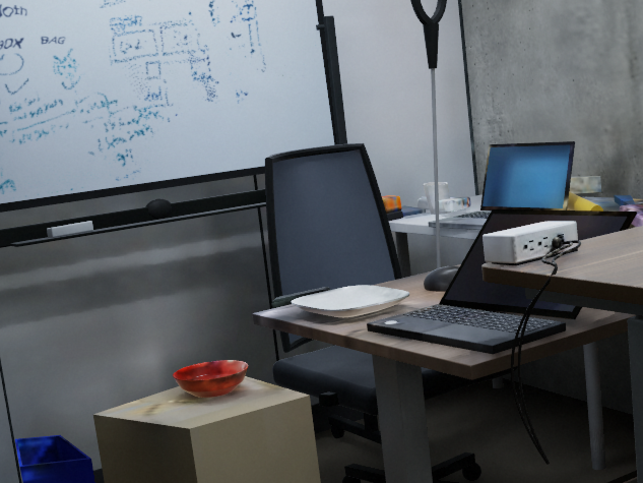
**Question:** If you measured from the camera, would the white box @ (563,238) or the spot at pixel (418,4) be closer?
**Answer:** white box @ (563,238)

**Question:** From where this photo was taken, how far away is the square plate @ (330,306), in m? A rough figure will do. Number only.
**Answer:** 2.4

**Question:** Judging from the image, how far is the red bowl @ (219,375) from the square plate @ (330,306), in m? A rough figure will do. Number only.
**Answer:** 0.3

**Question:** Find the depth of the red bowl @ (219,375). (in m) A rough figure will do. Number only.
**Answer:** 2.2

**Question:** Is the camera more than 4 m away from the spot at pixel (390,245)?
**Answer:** no

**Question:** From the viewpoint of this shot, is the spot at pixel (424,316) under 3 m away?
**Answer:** yes

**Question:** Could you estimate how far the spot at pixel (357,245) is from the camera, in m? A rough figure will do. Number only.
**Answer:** 3.1

